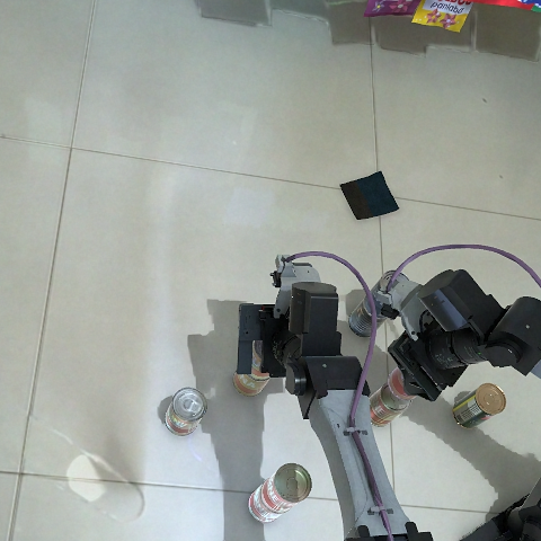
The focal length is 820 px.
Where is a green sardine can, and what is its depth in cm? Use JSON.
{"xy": [473, 406], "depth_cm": 133.3}
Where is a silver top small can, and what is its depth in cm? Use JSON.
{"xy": [185, 416], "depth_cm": 121.5}
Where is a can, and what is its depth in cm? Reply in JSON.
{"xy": [280, 484], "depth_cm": 111.6}
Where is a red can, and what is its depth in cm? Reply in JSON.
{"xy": [255, 502], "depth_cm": 121.2}
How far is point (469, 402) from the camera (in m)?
1.34
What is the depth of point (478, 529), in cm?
128.9
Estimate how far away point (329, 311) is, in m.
0.99
